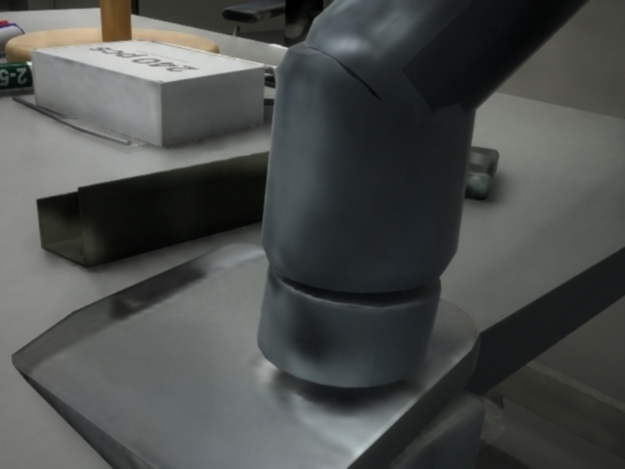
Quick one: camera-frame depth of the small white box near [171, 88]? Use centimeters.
Looking through the camera, the small white box near [171, 88] is about 34.9 centimeters away.
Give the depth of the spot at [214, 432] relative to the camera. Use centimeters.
The distance from the camera to the spot at [214, 432] comes out to 14.3 centimeters.
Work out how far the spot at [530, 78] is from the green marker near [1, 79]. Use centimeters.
distance from the spot at [530, 78] to the green marker near [1, 79] is roughly 86.6 centimeters
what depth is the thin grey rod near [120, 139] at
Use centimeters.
Along the camera's viewing axis, the thin grey rod near [120, 139] is 35.5 centimeters out.
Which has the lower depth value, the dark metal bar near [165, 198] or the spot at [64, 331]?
Looking at the dark metal bar near [165, 198] and the spot at [64, 331], the camera sits closer to the spot at [64, 331].
